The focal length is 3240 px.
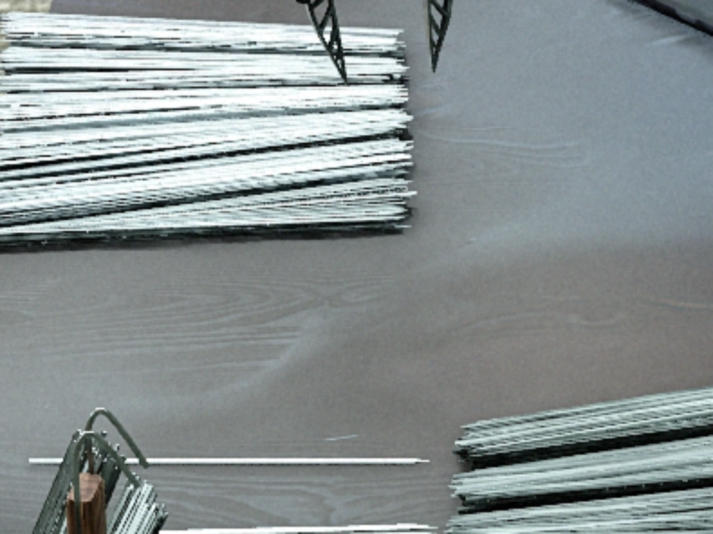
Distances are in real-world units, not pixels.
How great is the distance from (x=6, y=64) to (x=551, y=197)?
48.3cm

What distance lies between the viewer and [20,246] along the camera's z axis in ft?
8.021

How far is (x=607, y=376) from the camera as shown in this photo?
2262 millimetres

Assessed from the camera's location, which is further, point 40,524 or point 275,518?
point 275,518

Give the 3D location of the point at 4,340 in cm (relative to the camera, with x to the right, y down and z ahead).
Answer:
(-25.5, 5.3, 235.1)

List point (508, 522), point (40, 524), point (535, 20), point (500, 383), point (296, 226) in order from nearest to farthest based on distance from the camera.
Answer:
1. point (40, 524)
2. point (508, 522)
3. point (500, 383)
4. point (296, 226)
5. point (535, 20)

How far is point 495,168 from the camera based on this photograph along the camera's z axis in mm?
2484

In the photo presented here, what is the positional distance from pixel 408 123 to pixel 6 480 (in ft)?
1.648

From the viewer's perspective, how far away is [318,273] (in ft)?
7.837

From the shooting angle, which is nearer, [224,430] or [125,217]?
[224,430]

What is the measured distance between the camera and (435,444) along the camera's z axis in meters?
2.214

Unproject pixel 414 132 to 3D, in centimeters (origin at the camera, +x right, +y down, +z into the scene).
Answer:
(4.5, -10.5, 253.4)

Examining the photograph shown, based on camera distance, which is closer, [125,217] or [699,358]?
[699,358]

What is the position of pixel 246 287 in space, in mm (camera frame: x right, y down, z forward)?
(-81, 15, 2381)

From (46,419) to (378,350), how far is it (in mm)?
240

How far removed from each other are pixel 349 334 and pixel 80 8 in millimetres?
533

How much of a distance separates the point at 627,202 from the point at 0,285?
0.472 metres

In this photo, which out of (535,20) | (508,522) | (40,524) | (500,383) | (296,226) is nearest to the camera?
(40,524)

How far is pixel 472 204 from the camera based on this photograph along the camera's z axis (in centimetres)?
244.7

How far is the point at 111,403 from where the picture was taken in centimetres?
228.0

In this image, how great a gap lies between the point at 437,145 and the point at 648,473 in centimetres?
45.4

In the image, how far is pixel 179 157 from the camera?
8.248 feet

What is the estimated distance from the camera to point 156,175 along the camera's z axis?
2.482 meters
